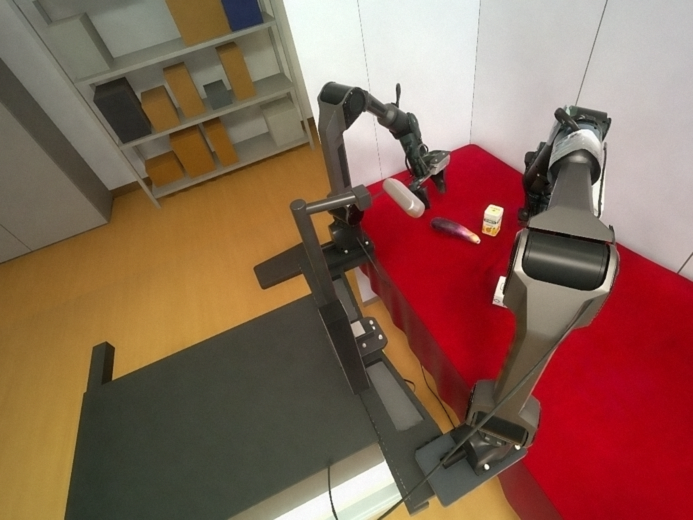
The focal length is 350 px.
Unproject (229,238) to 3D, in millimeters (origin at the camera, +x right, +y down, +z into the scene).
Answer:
(-836, -152, 2494)

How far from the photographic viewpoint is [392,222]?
3.865 feet

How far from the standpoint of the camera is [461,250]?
1.040 metres

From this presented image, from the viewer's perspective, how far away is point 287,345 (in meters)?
0.892

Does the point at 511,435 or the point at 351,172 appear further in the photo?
the point at 351,172

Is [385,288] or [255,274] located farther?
[255,274]

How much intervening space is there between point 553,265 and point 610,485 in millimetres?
521

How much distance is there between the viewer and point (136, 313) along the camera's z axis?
7.078 ft

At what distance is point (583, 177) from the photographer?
1.385 ft

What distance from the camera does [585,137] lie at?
0.440 m

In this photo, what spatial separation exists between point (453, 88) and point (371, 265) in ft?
2.281

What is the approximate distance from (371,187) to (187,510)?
1.078 meters

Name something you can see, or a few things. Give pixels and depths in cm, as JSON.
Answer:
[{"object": "eggplant", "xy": [441, 226], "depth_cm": 107.5}]

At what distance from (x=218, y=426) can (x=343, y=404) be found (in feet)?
0.937

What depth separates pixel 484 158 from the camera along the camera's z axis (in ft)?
4.359

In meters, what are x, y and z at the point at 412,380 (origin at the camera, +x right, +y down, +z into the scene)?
(0.295, 0.540, 1.565)

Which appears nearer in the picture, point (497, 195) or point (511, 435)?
point (511, 435)

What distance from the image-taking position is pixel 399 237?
44.25 inches
